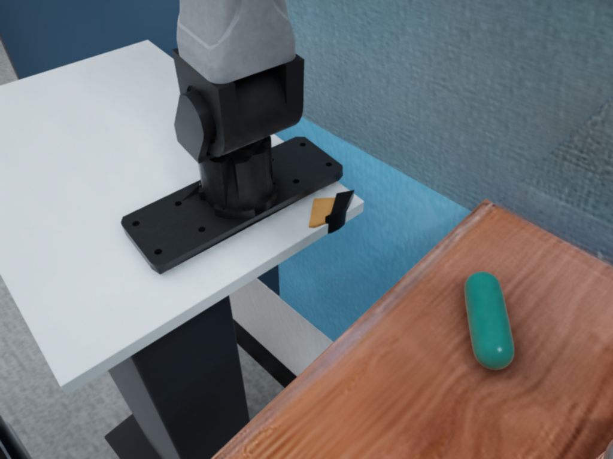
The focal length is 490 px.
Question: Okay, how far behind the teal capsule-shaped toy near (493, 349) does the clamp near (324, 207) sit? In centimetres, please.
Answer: roughly 14.3 cm

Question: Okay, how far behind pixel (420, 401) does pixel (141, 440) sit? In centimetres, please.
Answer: roughly 74.3 cm

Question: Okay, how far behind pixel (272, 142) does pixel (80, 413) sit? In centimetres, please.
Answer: roughly 58.7 cm

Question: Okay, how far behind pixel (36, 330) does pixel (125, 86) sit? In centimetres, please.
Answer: roughly 23.4 cm

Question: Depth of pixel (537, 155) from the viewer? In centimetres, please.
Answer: roughly 38.1 cm

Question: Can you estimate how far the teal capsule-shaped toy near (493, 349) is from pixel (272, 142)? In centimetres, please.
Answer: roughly 31.0 cm

